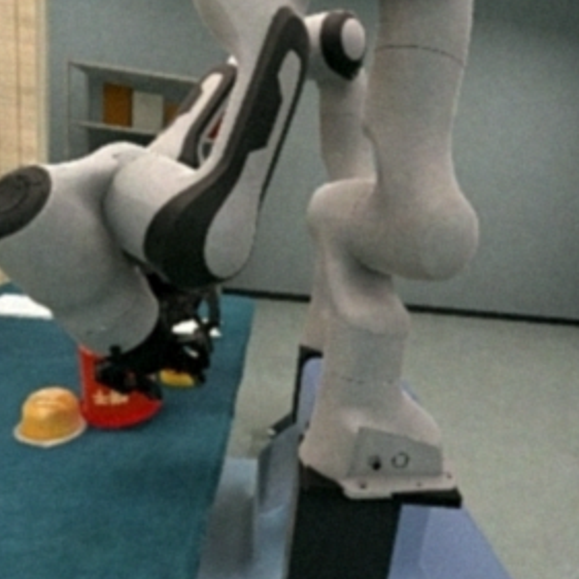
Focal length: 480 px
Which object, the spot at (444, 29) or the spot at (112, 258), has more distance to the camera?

the spot at (444, 29)

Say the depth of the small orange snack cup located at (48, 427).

0.667 meters

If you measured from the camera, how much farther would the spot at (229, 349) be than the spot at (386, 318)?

0.503 meters

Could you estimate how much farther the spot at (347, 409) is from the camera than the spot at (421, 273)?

0.089 meters

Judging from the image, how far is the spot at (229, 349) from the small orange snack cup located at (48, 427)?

0.469 meters

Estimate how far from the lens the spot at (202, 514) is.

0.550 meters

